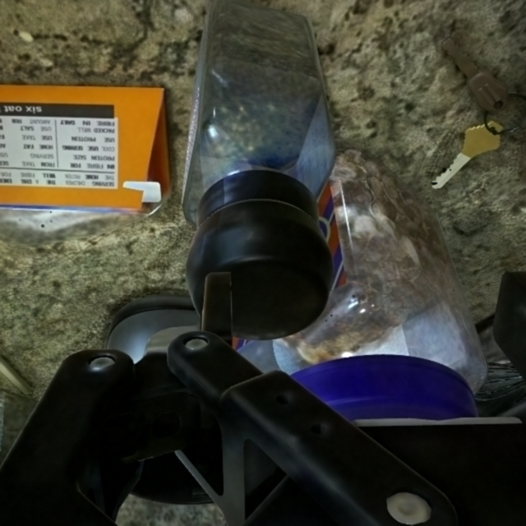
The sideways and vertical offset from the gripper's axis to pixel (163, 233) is 9.4 cm left and 6.5 cm down.
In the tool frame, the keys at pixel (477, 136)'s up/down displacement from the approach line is 0.9 cm up.
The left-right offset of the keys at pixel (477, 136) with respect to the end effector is 10.9 cm right.
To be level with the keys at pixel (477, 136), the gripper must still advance 19.7 cm.
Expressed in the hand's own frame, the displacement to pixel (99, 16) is 10.9 cm left, 7.7 cm up and 16.9 cm forward.
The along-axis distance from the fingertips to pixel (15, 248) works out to 24.1 cm.
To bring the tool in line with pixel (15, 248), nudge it left.
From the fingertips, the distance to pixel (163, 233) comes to 26.1 cm.
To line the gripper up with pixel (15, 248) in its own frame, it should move 20.3 cm left and 7.8 cm down.
